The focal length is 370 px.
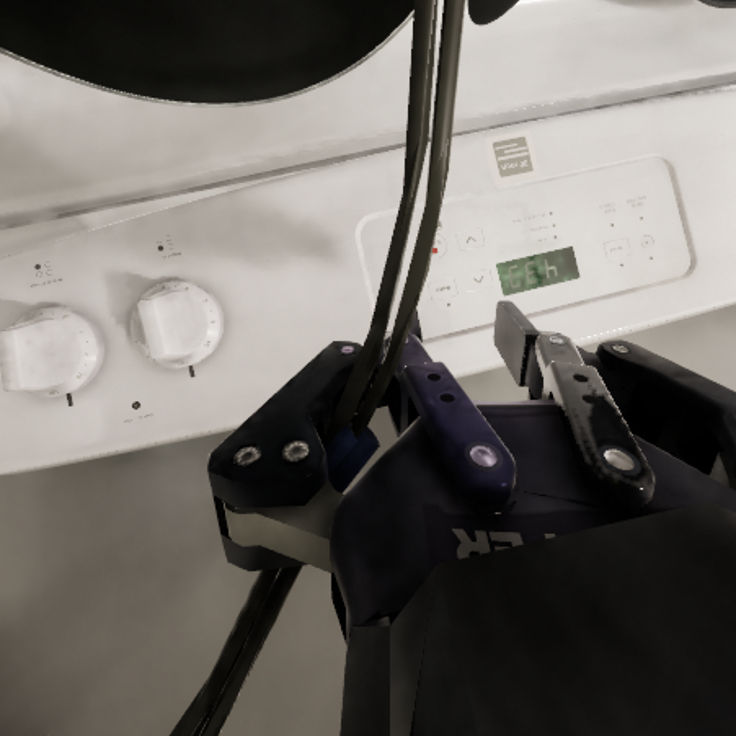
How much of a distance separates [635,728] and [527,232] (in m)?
0.250

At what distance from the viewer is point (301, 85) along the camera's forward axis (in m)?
0.167

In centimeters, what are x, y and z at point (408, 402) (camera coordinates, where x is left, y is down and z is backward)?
(-1.2, 0.5, -10.4)

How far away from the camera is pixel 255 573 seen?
33.0 cm

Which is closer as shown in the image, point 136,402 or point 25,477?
point 136,402

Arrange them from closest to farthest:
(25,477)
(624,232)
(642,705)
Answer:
1. (642,705)
2. (624,232)
3. (25,477)

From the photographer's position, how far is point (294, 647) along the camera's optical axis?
1.070ft

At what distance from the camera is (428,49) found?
0.046m

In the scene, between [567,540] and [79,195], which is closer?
[567,540]

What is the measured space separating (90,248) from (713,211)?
423 mm

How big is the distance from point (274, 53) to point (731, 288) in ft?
1.124

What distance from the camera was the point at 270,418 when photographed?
0.309 feet

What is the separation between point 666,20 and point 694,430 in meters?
0.385

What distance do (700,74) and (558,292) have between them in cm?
23.9

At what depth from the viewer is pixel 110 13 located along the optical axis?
15.3 centimetres

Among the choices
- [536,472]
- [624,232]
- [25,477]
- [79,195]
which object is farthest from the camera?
[25,477]

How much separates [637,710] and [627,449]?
2.07 inches

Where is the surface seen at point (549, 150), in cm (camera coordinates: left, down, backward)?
(-12.8, -15.5, -21.5)

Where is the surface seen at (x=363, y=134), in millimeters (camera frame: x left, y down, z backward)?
(2, -184, -243)

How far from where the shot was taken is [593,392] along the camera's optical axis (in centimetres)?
9.0

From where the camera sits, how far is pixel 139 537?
33.7 centimetres

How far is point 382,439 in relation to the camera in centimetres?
32.7

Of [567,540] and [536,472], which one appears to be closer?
[567,540]
